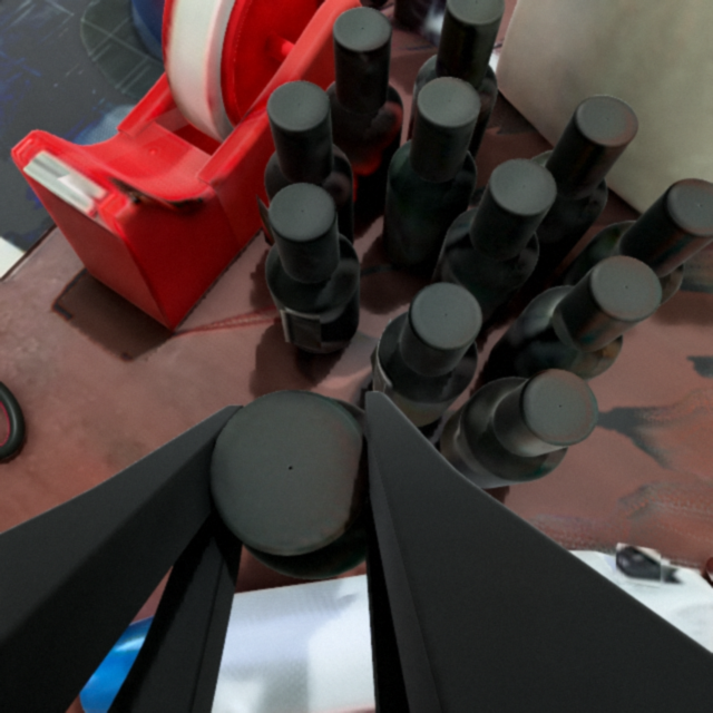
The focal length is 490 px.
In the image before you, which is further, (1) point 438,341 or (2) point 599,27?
(2) point 599,27

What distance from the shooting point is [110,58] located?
27.4 centimetres

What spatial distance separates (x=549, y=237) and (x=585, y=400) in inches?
3.45

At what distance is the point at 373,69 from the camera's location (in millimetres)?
173

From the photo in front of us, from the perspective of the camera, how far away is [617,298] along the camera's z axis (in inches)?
5.42

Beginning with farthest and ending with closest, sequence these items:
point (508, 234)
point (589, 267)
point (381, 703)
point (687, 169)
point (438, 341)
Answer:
point (687, 169) → point (589, 267) → point (508, 234) → point (438, 341) → point (381, 703)

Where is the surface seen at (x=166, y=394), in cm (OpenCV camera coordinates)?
(-8.5, 1.7, 21.8)

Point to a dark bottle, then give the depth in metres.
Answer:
[591, 342], 0.154 metres

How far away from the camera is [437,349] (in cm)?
13.4

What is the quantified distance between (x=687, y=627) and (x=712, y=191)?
13.7 cm

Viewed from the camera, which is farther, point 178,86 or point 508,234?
point 178,86

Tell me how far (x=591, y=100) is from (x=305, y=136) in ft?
0.307

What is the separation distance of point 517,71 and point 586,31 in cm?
5.6

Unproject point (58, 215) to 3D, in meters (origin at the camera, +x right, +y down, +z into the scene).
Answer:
(-0.116, -0.055, 0.189)

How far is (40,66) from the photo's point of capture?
27.2cm

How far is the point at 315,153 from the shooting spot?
6.56 inches

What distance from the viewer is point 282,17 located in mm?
204

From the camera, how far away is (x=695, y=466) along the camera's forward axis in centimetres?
20.9
